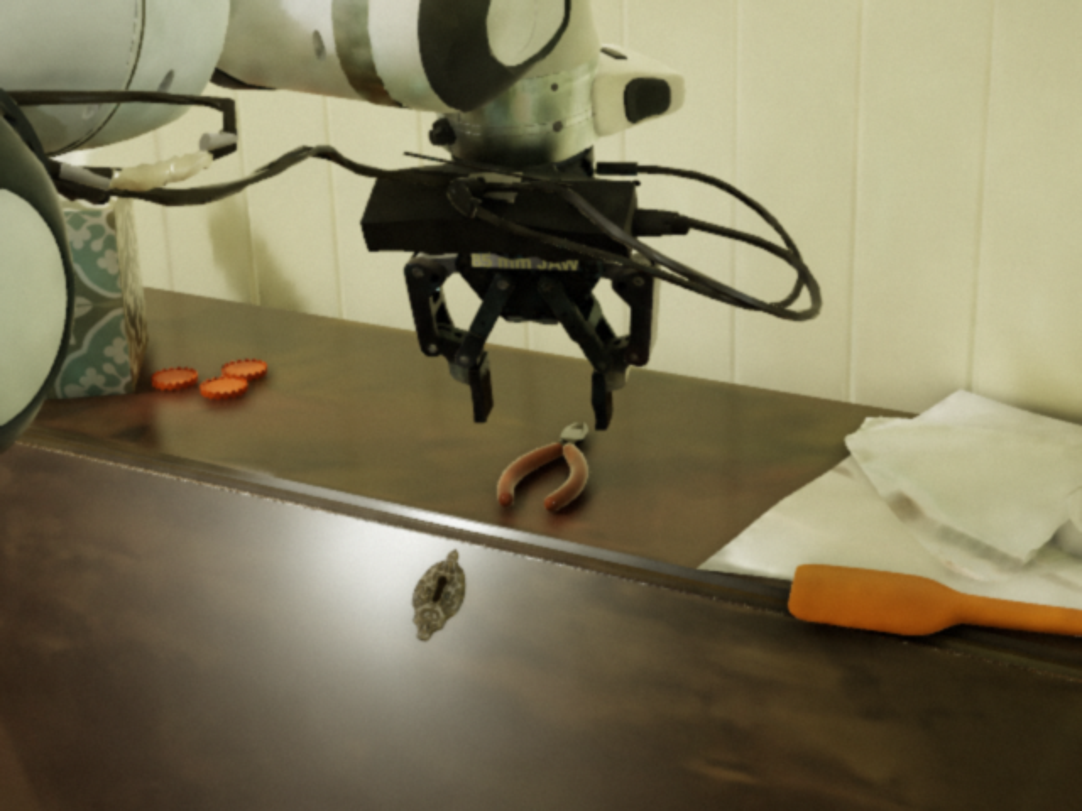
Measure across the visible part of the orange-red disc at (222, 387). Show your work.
True size: about 3.2 cm
Edge pixels: (201, 392), (246, 383)
Apparent size = sqrt((246 - 201)^2 + (392 - 383)^2) = 46 px
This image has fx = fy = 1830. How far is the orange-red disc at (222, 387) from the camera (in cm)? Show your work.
Depth = focal length * true size / apparent size = 1830 * 3.2 / 46 = 127.3 cm
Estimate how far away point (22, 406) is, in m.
0.516
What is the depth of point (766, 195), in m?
1.212
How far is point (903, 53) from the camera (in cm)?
113.5
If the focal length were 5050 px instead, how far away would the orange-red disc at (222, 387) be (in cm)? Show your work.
Depth = focal length * true size / apparent size = 5050 * 3.2 / 46 = 351.3 cm
